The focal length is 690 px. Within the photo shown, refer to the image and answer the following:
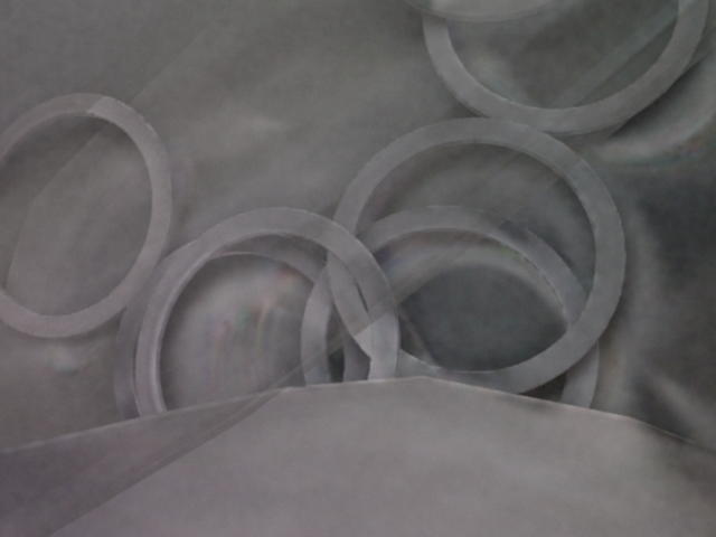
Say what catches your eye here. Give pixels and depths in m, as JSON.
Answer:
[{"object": "translucent grey ring", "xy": [614, 236], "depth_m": 0.135}]

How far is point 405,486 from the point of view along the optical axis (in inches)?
3.22

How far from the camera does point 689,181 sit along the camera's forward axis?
0.450 ft

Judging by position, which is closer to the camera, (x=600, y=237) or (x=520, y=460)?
(x=520, y=460)

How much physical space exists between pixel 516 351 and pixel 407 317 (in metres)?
0.023

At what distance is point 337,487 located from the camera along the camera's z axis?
81 millimetres

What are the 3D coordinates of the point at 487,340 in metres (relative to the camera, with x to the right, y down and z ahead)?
(0.026, 0.015, 0.141)

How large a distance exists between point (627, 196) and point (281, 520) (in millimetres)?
98

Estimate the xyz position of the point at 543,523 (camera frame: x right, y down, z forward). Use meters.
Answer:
(0.021, 0.029, 0.078)

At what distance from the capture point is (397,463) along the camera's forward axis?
8.4 centimetres

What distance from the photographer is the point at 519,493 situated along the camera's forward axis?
0.082 m

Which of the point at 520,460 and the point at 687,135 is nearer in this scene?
the point at 520,460

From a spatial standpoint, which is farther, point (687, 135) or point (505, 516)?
point (687, 135)

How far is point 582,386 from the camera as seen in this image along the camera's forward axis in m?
0.132

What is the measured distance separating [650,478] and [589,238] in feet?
0.206

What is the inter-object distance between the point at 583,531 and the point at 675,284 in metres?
0.072

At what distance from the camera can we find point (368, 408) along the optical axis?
9.2cm

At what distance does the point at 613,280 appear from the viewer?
0.436 ft
